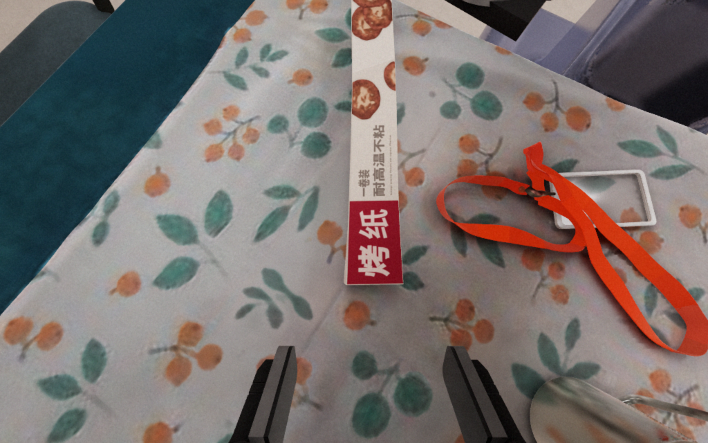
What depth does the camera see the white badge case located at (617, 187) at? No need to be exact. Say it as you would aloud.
twenty-five centimetres
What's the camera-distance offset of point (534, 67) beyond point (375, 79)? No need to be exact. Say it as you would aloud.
five centimetres
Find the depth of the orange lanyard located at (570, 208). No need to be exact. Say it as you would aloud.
twenty-three centimetres
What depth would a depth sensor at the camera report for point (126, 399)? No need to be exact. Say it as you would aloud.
twenty-two centimetres
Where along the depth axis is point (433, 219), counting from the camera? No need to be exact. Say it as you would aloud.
twenty-five centimetres
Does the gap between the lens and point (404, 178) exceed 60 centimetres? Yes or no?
no
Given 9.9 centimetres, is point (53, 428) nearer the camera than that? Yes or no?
no
